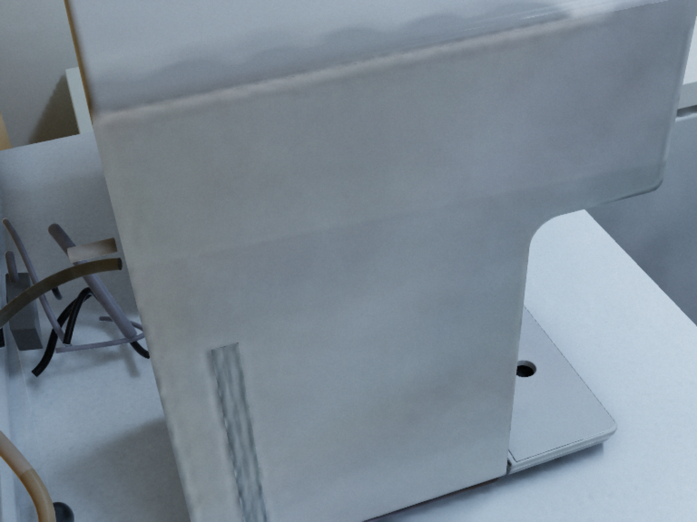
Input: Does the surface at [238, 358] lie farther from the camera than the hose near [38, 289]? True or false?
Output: False.
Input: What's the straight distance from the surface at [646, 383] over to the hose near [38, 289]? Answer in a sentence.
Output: From the surface at [646, 383] to the hose near [38, 289] it is 502 millimetres.
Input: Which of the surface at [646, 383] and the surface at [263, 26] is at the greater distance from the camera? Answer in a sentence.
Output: Between the surface at [646, 383] and the surface at [263, 26], the object deeper in the scene is the surface at [646, 383].
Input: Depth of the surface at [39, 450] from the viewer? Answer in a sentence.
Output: In this image, the depth of the surface at [39, 450] is roughly 762 millimetres.
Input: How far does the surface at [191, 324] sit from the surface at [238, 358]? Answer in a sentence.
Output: The vector from the surface at [238, 358] to the surface at [191, 324] has a length of 41 millimetres.
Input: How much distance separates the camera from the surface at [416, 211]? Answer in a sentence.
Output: The surface at [416, 211] lies at roughly 519 millimetres from the camera.
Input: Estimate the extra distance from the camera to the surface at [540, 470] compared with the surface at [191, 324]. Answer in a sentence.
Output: The distance from the camera to the surface at [540, 470] exceeds that to the surface at [191, 324] by 212 millimetres.
